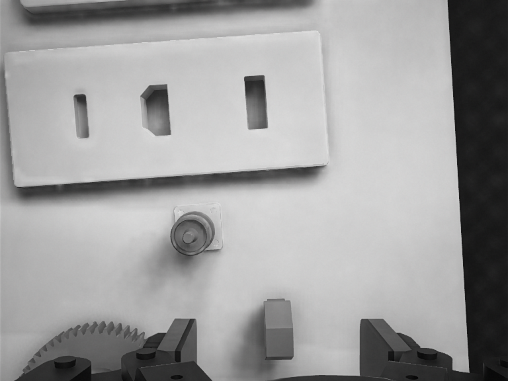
Relative to where the gripper currently aims, the gray stepped cylinder seen at column 198, row 225 lies 27 mm to the left and 40 mm up.
For the jaws to point directly at pixel column 473, row 118, the camera frame direction is up.
In its own frame, the gripper should go toward the gray short peg seen at column 279, row 339 by 1 mm to the right and 1 mm up.
To line the gripper up with pixel column 96, row 237, it needs to move 69 mm to the left.
The forward offset of the gray short peg seen at column 279, row 339 from the gripper's fingertips along the gripper's axis is 10 mm.
Centering the claw on pixel column 43, row 317 means moving it 89 mm to the left and 2 mm up.
Seen from the wrist camera, pixel column 473, row 118 is offset from the fingertips by 78 mm to the right.
Only counting the approach direction, the gray stepped cylinder seen at column 198, row 225 is forward of the fingertip plane by 11 mm.
